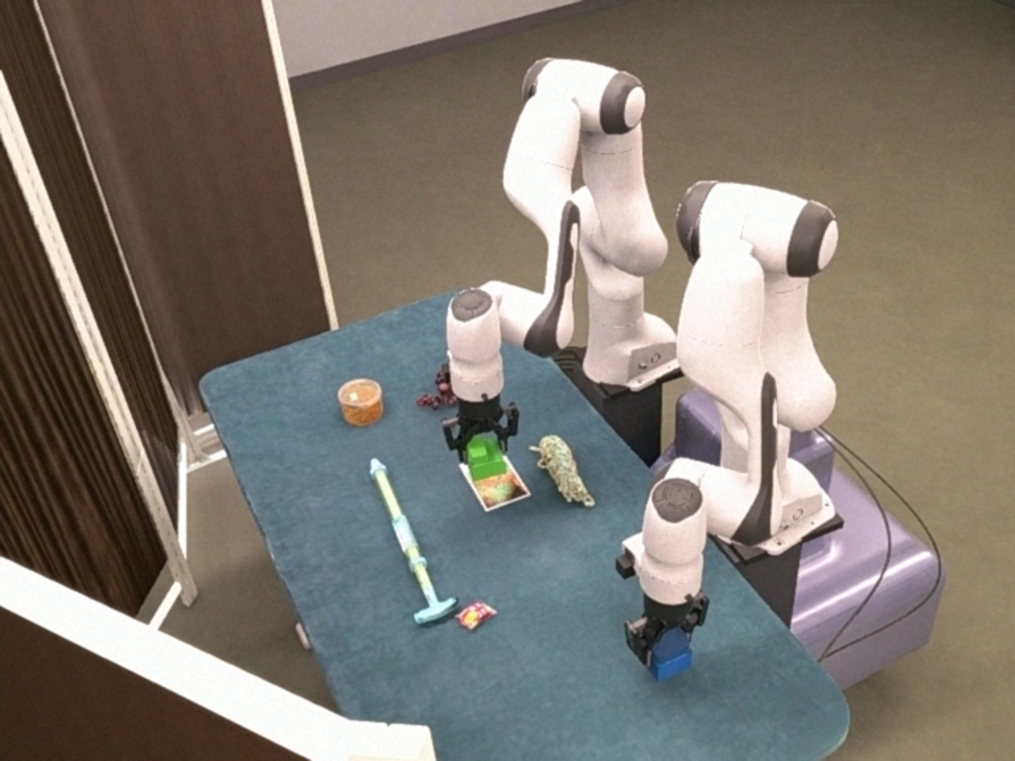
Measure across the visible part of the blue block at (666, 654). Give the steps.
Real size: about 6.5 cm
Edges: (651, 662), (689, 643)
Apparent size = sqrt((689 - 651)^2 + (662 - 643)^2) = 42 px
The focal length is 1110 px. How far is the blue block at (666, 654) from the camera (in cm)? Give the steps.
Depth = focal length * real size / apparent size = 1110 * 6.5 / 42 = 171.8 cm
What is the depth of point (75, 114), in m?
2.636
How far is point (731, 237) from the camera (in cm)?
148.3
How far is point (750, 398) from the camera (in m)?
1.490
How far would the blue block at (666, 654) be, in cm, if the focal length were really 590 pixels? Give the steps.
Depth = focal length * real size / apparent size = 590 * 6.5 / 42 = 91.3 cm
